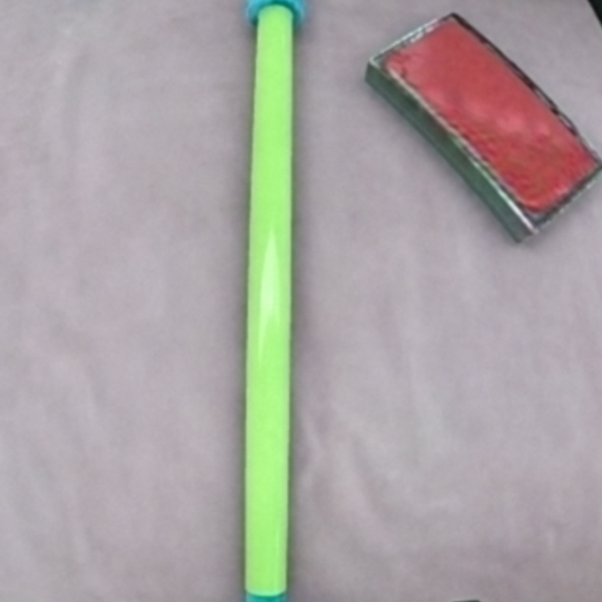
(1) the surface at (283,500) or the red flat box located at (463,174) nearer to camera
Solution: surface at (283,500)
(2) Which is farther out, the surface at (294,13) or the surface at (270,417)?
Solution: surface at (294,13)
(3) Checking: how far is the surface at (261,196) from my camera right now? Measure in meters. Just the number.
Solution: 0.201
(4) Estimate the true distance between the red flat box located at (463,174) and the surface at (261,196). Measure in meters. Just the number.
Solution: 0.105
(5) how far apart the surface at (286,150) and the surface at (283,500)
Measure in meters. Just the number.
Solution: 0.153
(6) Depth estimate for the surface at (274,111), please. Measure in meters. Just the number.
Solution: 0.210
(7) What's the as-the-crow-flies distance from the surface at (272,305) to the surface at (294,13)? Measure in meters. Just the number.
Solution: 0.171
